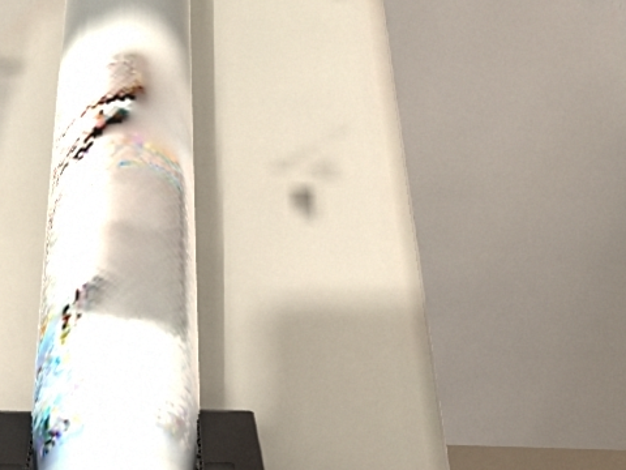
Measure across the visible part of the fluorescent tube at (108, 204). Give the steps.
Actual size ≈ 2.4 cm
Edge pixels: (48, 204), (193, 204)
Apparent size = 193 − 48 = 145 px
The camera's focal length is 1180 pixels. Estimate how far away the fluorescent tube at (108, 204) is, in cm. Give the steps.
Depth = focal length × actual size ÷ apparent size = 1180 × 2.4 ÷ 145 = 19.5 cm
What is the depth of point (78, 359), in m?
0.167
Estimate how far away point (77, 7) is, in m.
0.223
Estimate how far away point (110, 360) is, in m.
0.166
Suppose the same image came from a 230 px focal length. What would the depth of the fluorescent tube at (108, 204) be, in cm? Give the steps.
Depth = focal length × actual size ÷ apparent size = 230 × 2.4 ÷ 145 = 3.8 cm
